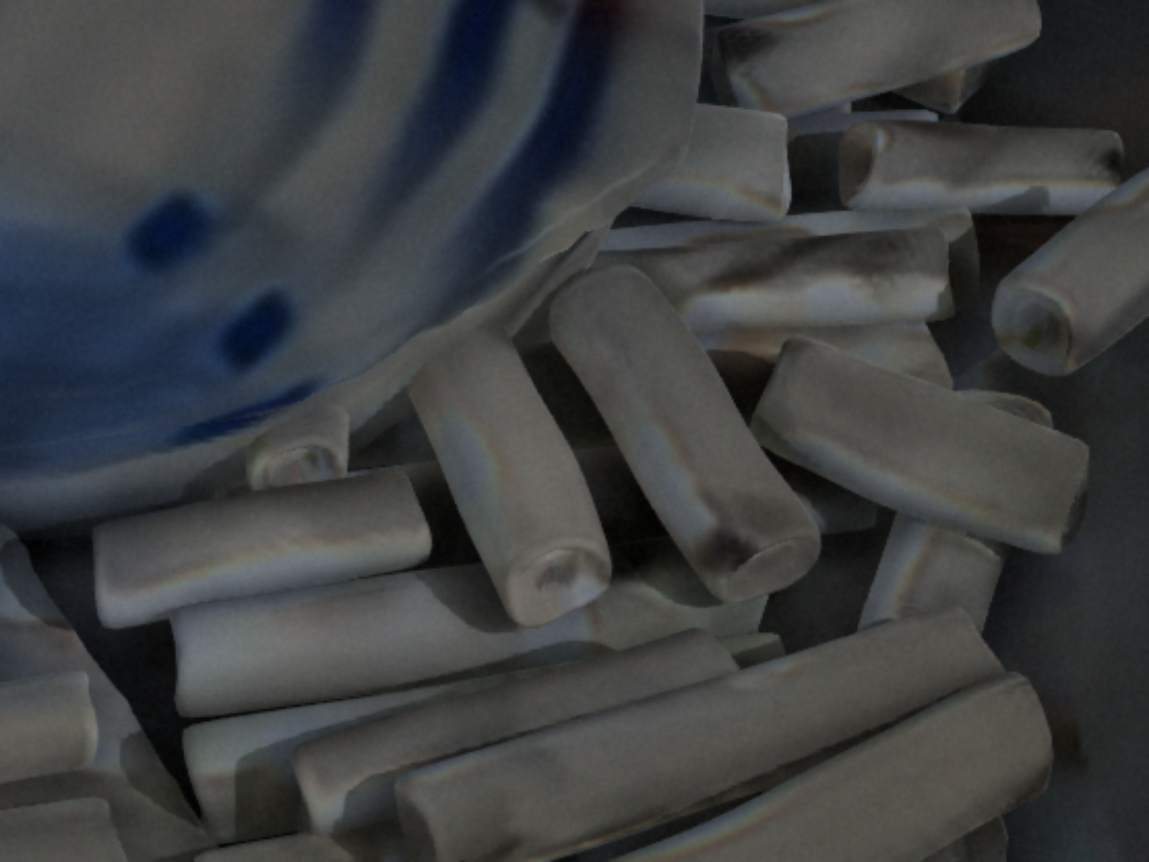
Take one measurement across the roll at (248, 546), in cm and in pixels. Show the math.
Real span ≈ 5.2 cm
Opposite edges: (95, 579), (421, 510)
Apparent span = √((421 − 95)² + (579 − 510)²) = 333 px
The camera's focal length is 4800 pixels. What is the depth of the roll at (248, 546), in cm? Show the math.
Depth = focal length × real span / apparent span = 4800 × 5.2 / 333 = 75.0 cm
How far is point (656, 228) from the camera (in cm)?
81.5
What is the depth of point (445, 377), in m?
0.768
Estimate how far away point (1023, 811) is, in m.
0.737
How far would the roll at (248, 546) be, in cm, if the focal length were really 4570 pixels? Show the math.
Depth = focal length × real span / apparent span = 4570 × 5.2 / 333 = 71.4 cm
